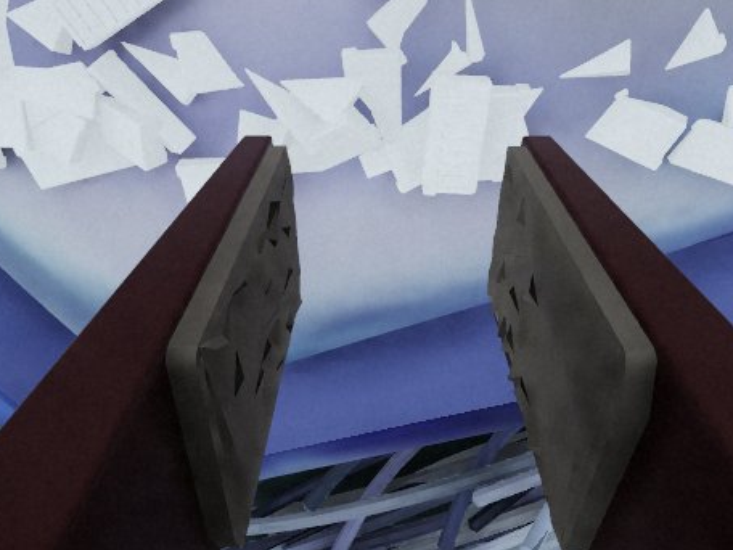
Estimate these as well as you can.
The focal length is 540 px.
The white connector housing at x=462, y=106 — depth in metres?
I'd say 0.088 m.
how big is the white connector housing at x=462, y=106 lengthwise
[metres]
It comes to about 0.020 m.
